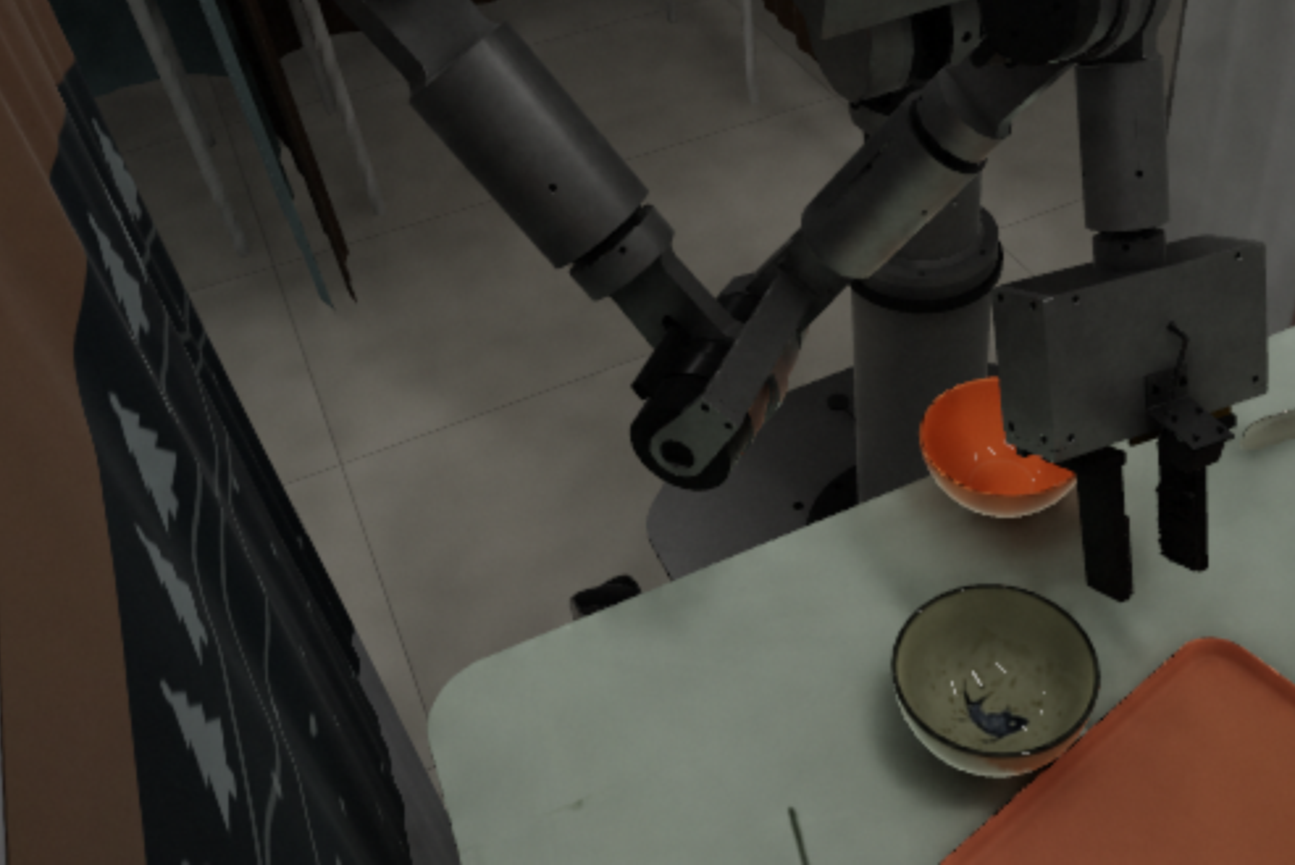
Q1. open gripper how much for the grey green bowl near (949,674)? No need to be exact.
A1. About 12 cm across.

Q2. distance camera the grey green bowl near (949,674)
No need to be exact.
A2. Somewhere near 74 cm.

